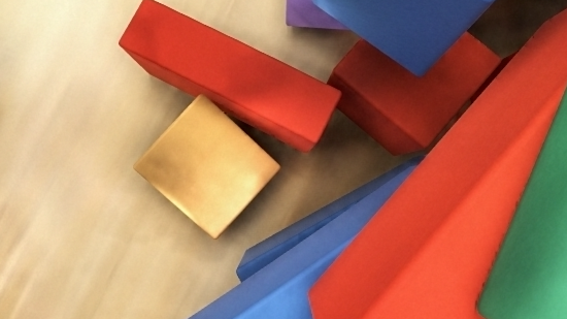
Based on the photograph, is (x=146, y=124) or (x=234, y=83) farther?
(x=146, y=124)

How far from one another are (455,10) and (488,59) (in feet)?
0.209

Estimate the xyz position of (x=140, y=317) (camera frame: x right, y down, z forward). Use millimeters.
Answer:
(-55, 60, 158)

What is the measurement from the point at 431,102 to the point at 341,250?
0.208 feet

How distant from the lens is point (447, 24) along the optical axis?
78mm

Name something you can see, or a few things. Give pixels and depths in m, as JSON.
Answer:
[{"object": "red block", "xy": [212, 71], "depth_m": 0.126}]

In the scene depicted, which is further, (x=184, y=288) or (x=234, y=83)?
(x=184, y=288)

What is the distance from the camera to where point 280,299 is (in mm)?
87

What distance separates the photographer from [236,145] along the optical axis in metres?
0.145

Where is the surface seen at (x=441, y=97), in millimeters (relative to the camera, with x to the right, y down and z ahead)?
(48, -19, 128)

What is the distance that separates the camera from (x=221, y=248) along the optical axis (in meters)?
0.159

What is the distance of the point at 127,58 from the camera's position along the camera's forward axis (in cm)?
16.3

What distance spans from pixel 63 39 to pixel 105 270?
0.096 meters

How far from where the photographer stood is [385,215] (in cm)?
8.0

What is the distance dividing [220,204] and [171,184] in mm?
18

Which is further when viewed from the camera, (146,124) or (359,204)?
(146,124)

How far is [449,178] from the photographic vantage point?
64 millimetres

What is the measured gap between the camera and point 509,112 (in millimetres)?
64
